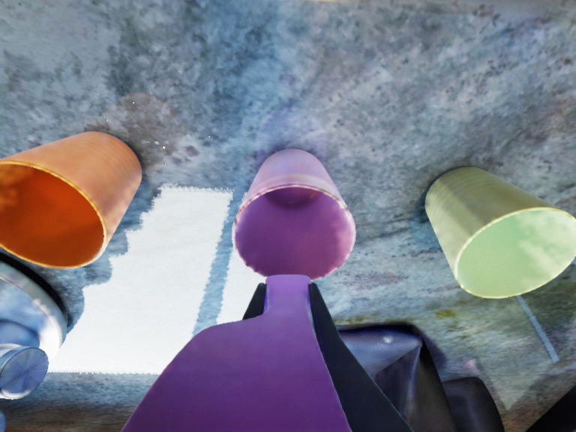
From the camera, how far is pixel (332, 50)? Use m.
Around 0.207 m.
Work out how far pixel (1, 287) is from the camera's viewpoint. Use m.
Around 0.293 m.
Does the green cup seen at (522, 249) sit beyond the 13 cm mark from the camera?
Yes.
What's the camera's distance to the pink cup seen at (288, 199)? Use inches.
Around 10.6 in.
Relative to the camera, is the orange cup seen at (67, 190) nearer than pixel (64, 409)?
Yes.
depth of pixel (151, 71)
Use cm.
Around 21.4 cm.
